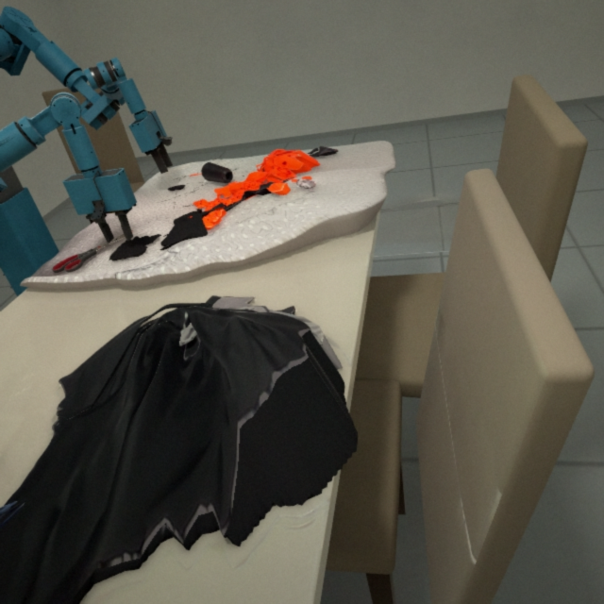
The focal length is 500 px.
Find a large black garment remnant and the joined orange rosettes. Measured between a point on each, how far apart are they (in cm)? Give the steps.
Large black garment remnant: pixel (178, 461), depth ≈ 67.1 cm
Joined orange rosettes: pixel (248, 184), depth ≈ 145.0 cm
Offset across the image ≈ 55.1 cm
Depth offset = 145.0 - 67.1 = 77.9 cm
Straight-line distance = √(offset across the image² + depth offset²) = √(55.1² + 77.9²) = 95.4 cm
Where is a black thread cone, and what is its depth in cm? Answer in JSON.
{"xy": [213, 169], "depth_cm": 157.5}
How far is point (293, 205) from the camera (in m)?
1.185
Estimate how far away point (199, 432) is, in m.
0.700
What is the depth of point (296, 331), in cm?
80.1
